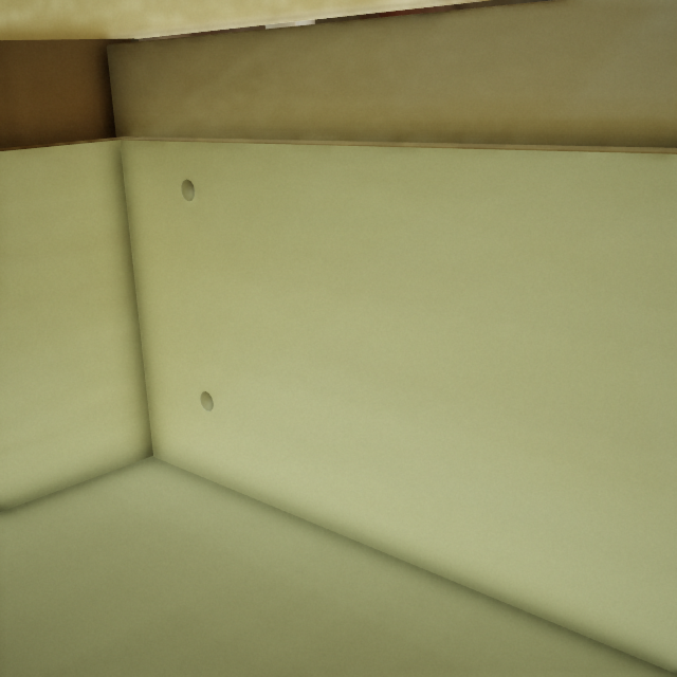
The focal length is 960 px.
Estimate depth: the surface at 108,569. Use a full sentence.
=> The surface at 108,569 sits 0.324 meters from the camera.
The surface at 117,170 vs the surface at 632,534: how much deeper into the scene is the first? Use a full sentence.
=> The surface at 117,170 sits deeper in the scene than the surface at 632,534, by 0.131 meters.
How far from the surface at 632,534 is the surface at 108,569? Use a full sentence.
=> As the crow flies, the surface at 108,569 to the surface at 632,534 is 0.173 meters.
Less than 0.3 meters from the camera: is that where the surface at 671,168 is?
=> yes
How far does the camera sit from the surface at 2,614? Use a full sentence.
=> The camera sees the surface at 2,614 at a depth of 0.300 meters.
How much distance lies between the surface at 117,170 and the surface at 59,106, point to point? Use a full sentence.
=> The real-world distance between the surface at 117,170 and the surface at 59,106 is approximately 0.036 meters.
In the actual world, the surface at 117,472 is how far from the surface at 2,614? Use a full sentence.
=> The distance from the surface at 117,472 to the surface at 2,614 is 0.109 meters.
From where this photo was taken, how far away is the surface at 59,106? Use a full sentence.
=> The distance between the lens and the surface at 59,106 is 0.389 meters.
